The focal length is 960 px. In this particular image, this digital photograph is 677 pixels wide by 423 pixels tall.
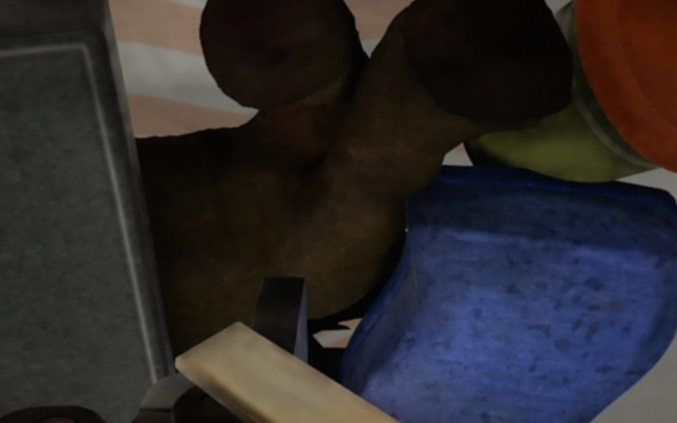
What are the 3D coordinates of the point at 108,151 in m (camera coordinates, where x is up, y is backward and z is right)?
(0.011, -0.175, -0.042)

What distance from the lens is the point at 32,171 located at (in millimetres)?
173

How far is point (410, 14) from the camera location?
167 millimetres

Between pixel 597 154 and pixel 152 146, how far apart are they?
10.6 cm

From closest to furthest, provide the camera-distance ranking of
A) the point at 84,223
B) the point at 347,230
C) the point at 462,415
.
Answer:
the point at 84,223 < the point at 347,230 < the point at 462,415

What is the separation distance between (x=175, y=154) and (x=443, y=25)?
0.311 feet

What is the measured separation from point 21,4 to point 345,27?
0.058 meters

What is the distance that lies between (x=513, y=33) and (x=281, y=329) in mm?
64

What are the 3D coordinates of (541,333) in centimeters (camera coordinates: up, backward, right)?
(-2.9, -23.1, 4.9)

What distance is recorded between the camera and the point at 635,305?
0.718 ft

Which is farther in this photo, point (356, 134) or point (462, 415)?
point (462, 415)

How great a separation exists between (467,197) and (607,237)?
32mm

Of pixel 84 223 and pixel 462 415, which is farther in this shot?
pixel 462 415

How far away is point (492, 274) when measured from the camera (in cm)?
21.7

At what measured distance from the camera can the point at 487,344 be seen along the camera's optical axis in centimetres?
23.6

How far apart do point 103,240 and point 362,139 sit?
0.184 feet

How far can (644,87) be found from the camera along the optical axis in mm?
195

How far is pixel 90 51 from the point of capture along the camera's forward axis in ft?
0.536

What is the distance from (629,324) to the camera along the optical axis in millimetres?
224

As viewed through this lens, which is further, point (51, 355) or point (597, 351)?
point (597, 351)

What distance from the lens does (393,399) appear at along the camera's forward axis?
0.841 ft

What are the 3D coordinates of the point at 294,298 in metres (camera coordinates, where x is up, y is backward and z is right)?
(-0.013, -0.147, -0.007)

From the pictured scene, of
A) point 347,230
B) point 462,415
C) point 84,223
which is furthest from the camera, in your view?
point 462,415
